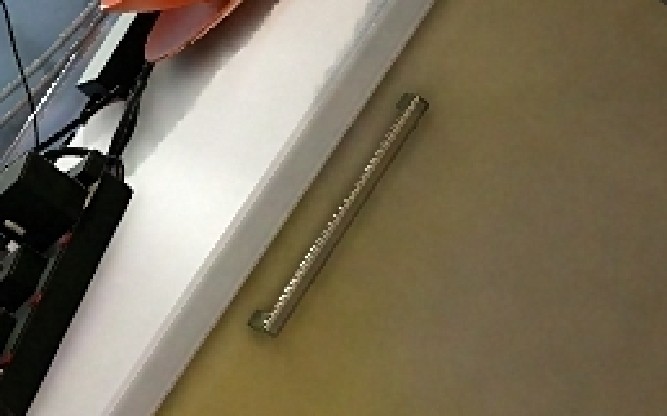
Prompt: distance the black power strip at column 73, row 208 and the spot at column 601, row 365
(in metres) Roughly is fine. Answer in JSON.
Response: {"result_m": 0.4}

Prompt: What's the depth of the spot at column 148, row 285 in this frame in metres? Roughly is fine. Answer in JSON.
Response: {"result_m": 2.5}

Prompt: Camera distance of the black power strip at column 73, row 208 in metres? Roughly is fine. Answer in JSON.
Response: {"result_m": 2.6}

